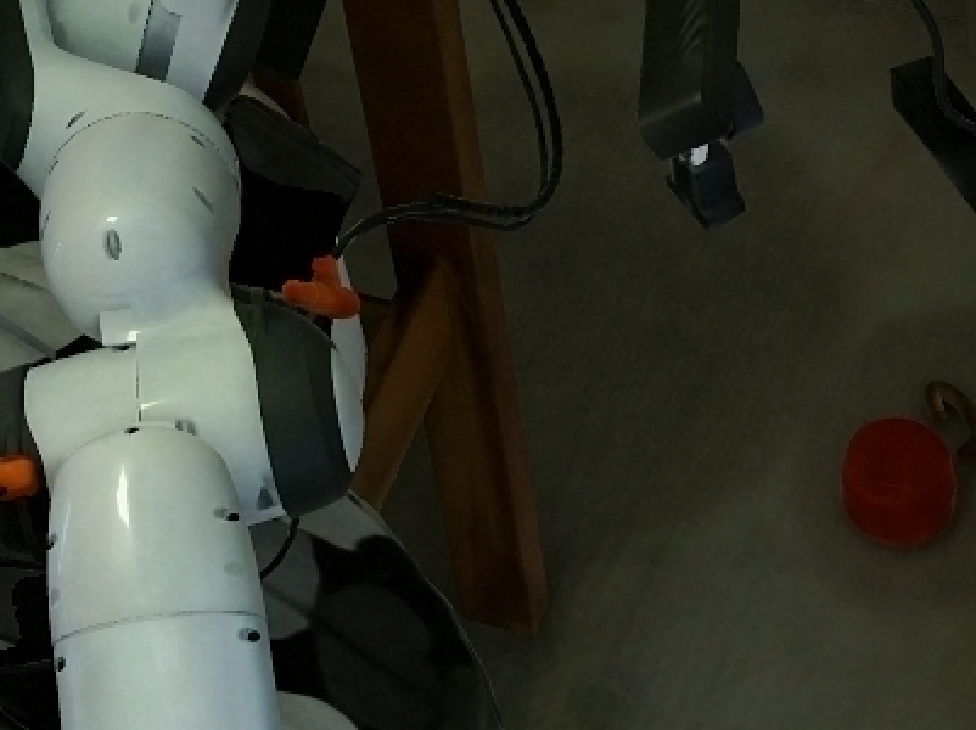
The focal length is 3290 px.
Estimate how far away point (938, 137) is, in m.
1.653
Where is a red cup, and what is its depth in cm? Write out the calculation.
Location: (899, 475)
Endpoints: (898, 416), (898, 544)
Span in the image = 544 - 416 = 128 px
Physical span ≈ 11.9 cm
Depth = focal length · physical span / span in the image = 3290 · 11.9 / 128 = 305.9 cm
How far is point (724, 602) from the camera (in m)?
3.079
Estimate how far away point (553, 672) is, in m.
3.064
